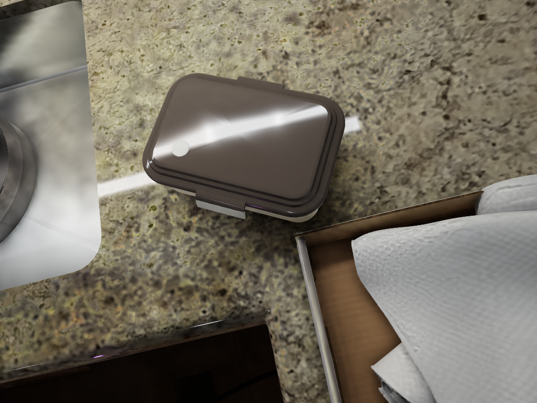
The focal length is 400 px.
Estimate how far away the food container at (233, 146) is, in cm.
39.3
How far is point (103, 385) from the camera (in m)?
1.226
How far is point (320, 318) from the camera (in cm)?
34.9
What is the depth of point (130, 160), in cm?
46.7
